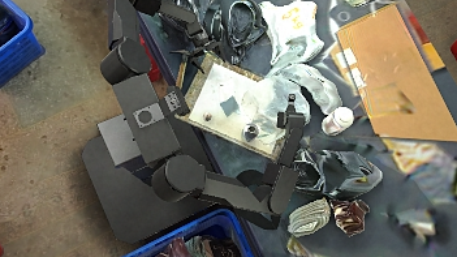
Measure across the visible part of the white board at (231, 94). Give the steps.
Physical size ≈ 28.6 cm
Edges: (216, 131), (240, 75)
Size in the image = sqrt((240 - 216)^2 + (131 - 75)^2) = 61 px
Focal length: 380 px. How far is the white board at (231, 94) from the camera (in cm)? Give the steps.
Depth = focal length * physical size / size in the image = 380 * 28.6 / 61 = 178.2 cm
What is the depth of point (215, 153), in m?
1.634
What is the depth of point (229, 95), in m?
1.680
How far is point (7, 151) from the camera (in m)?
2.181
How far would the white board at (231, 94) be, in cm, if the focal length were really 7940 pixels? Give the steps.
Depth = focal length * physical size / size in the image = 7940 * 28.6 / 61 = 3722.7 cm
